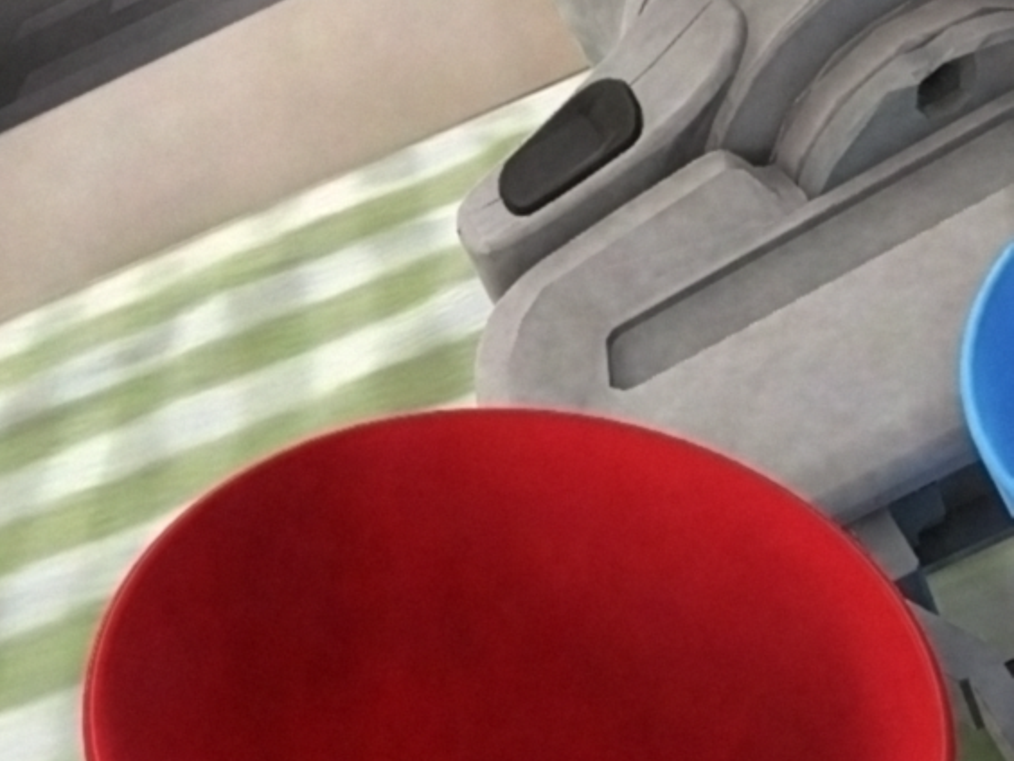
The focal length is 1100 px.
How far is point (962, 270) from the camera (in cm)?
17.3
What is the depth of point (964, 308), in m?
0.169
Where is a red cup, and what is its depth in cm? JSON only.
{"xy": [738, 718], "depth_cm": 11.5}
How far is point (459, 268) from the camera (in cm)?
44.9
